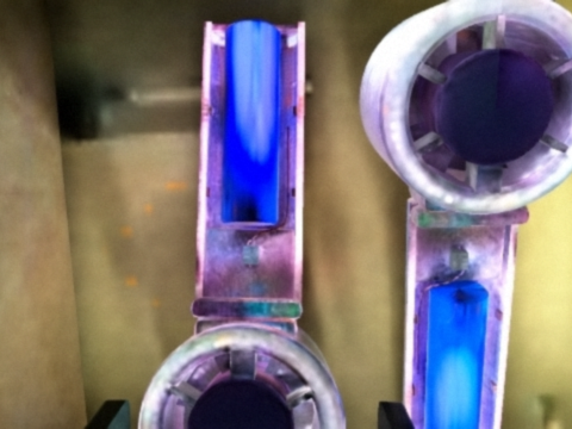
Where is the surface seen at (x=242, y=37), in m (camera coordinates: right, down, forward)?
(-0.014, -0.057, 0.172)

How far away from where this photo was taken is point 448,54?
166 millimetres

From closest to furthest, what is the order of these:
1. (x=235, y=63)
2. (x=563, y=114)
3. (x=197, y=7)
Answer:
(x=563, y=114) < (x=235, y=63) < (x=197, y=7)

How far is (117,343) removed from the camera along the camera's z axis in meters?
0.20

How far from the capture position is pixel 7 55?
16.7 cm

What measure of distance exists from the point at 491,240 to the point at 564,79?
5.5 cm

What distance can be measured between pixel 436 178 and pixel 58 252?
13.6 cm

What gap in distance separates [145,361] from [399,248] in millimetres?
107

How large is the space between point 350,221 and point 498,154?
0.07 m

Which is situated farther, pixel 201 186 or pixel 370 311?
pixel 370 311

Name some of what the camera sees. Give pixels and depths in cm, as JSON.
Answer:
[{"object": "pinkish-white housing", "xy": [461, 118], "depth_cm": 14.2}, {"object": "pink fan housing", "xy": [241, 124], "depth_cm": 16.9}]

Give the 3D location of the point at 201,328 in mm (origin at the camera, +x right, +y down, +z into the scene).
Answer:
(-26, 35, 163)

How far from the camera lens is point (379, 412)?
147mm

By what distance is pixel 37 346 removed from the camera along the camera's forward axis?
0.18 metres

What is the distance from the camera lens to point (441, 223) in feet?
0.53

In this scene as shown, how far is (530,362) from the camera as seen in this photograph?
20.4 cm

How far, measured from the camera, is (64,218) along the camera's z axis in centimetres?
19.9

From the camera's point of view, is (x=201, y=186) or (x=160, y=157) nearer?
(x=201, y=186)
